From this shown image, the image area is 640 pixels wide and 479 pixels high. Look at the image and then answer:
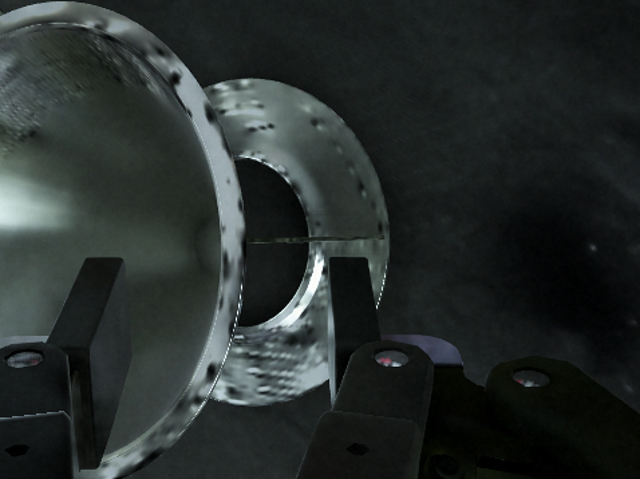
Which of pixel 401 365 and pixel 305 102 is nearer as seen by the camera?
pixel 401 365

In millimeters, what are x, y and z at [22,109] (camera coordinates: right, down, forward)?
(-75, -33, 247)

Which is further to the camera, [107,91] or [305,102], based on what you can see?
[305,102]

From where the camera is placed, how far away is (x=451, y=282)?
0.864 feet

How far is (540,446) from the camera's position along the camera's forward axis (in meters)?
0.12

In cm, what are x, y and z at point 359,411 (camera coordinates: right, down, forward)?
(0.5, 2.2, 12.4)

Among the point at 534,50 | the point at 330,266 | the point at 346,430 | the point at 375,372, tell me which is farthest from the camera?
the point at 534,50

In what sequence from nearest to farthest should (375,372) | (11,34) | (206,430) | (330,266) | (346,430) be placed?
(346,430), (375,372), (330,266), (11,34), (206,430)

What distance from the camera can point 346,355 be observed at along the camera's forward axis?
0.15 meters

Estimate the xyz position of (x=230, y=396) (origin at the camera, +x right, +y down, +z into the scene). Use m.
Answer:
(-0.027, 0.047, 0.296)

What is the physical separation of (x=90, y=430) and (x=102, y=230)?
0.13 metres

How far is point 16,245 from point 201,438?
8.5 cm

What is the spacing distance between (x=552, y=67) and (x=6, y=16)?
0.435 ft

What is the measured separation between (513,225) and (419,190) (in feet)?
0.09

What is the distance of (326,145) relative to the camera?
279mm

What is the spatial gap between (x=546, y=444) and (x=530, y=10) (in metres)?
0.15

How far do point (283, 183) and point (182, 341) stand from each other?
0.200 ft

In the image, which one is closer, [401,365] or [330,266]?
[401,365]

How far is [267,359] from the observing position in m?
0.29

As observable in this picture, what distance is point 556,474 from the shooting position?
0.13m

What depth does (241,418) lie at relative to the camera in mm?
296

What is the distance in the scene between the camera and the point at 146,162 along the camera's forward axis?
0.872 feet

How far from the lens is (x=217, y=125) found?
0.20m
